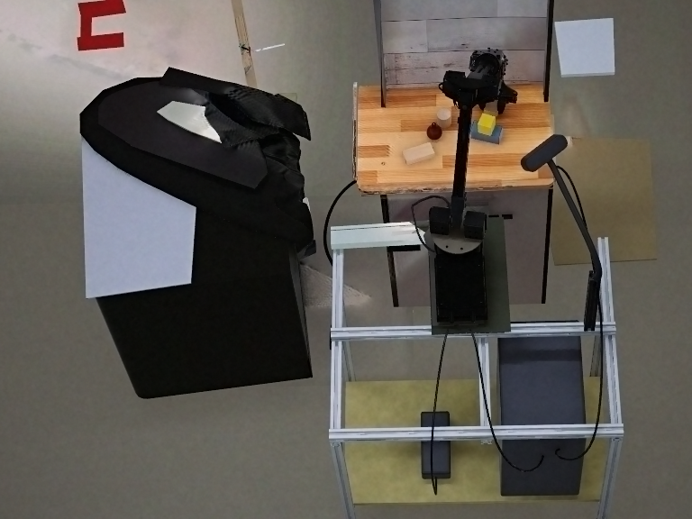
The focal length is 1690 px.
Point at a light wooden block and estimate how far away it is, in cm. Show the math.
Location: (421, 150)
Edge pixels: (403, 158), (433, 149)
Span in the image = sqrt((433 - 403)**2 + (158 - 149)**2) = 31 px
Actual span ~ 6.3 cm
Distance = focal length * actual span / span in the image = 1690 * 6.3 / 31 = 343.5 cm
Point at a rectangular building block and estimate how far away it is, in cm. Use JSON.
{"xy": [487, 139], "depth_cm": 342.5}
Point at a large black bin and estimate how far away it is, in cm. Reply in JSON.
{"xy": [223, 317], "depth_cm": 350.9}
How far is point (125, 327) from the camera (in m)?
3.50
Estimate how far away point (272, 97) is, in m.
3.51
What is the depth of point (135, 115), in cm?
354.9
